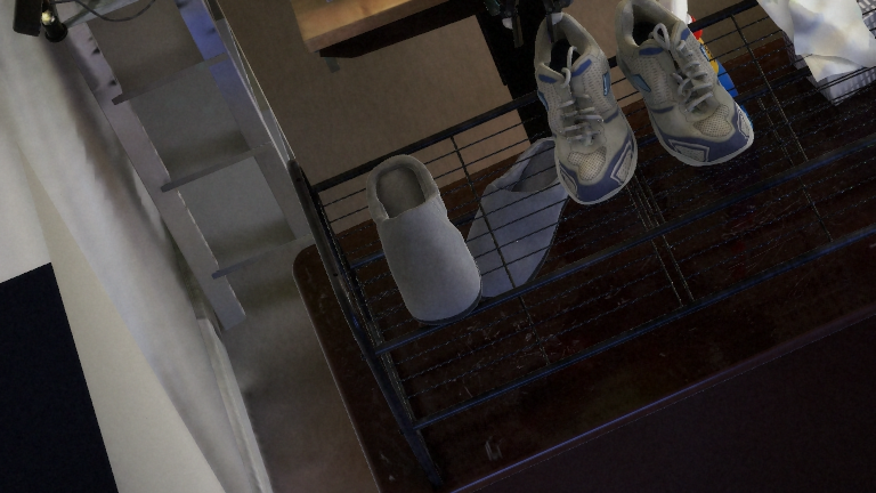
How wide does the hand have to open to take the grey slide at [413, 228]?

~0.3 feet

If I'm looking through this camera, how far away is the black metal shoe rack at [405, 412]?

~14.6 feet

